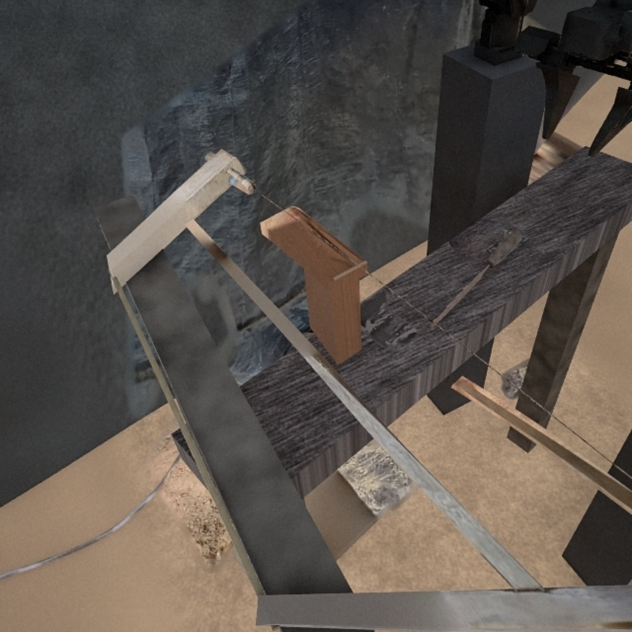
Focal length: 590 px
What depth does the camera see the thin grey cord near (12, 574) at? Give it in feet. Answer in a sentence.

The camera's distance to the thin grey cord near (12, 574) comes out to 4.8 ft.

How far away does the small brown wooden block near (336, 290) sit from the point where this was shot? Give it in feet. Answer in a sentence.

The small brown wooden block near (336, 290) has a depth from the camera of 2.3 ft.

For the spot at (296, 63) and the spot at (169, 471), whose distance to the camera is larger? Answer in a sentence.

Of the spot at (296, 63) and the spot at (169, 471), the more distant from the viewpoint is the spot at (169, 471).

